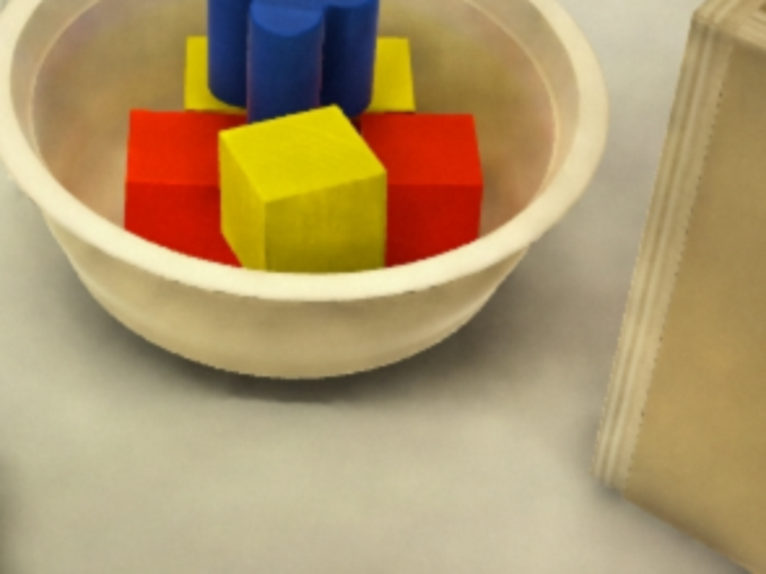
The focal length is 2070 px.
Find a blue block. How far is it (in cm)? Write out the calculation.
Pixel: (276, 1)
Edges: (208, 23), (379, 23)
Span in the image = 379 - 208 = 171 px
Physical span ≈ 4.3 cm
Depth = focal length · physical span / span in the image = 2070 · 4.3 / 171 = 52.1 cm
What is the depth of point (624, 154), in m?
0.60
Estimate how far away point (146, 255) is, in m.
0.46
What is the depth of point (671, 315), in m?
0.46
